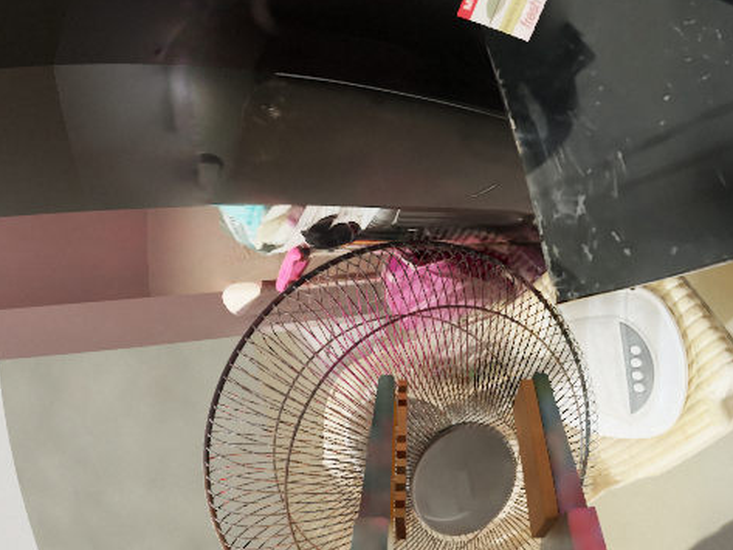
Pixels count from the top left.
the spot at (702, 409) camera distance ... 18.1 inches.
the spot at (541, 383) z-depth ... 4.1 inches.
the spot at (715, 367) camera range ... 17.5 inches.
